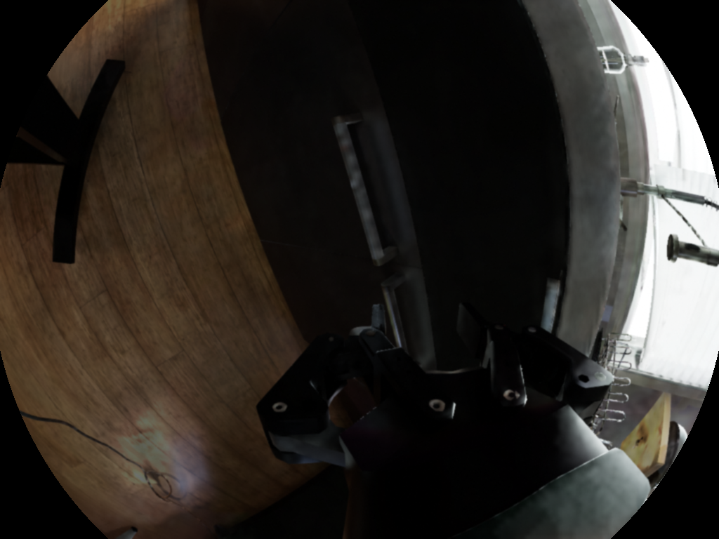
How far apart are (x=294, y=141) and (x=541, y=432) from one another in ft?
1.387

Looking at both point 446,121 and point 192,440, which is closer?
point 446,121

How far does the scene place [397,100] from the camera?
0.651ft

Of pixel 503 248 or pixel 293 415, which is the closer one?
pixel 293 415

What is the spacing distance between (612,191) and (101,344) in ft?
3.727

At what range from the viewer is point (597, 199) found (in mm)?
104

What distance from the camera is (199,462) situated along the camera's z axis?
0.744 m

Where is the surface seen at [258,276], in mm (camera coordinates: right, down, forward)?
(-366, 27, 867)

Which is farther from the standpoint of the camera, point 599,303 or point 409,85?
point 409,85

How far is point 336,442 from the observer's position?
6.6 centimetres

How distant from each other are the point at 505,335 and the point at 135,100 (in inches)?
41.31

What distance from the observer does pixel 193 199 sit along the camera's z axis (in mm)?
678

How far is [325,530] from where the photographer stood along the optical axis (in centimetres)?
77.7

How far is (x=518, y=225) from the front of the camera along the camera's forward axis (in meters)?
0.173

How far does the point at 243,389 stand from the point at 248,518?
3.489 ft

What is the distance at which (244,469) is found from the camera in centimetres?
89.3

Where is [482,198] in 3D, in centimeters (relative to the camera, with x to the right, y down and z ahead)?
(10.2, -5.8, 18.8)
